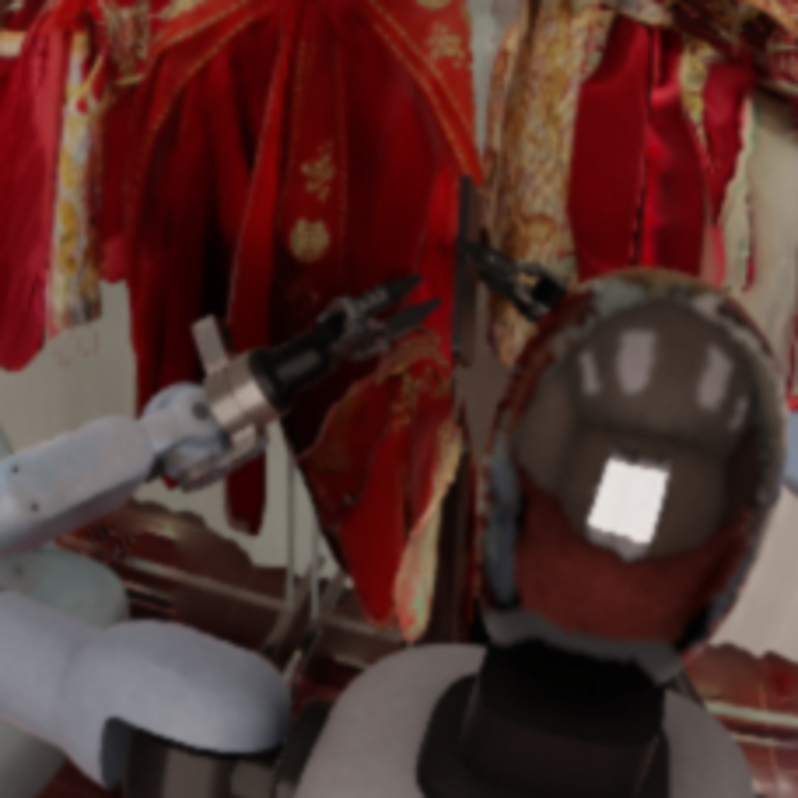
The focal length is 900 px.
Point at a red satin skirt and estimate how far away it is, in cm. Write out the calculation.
Location: (610, 208)
Endpoints: (574, 128), (685, 118)
Size in the image = sqrt((685 - 574)^2 + (128 - 118)^2) = 111 px
True size ≈ 14.1 cm
Distance from the camera = focal length * true size / size in the image = 900 * 14.1 / 111 = 114.3 cm
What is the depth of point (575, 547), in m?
0.33
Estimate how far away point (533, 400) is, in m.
0.35
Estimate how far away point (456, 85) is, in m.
1.08
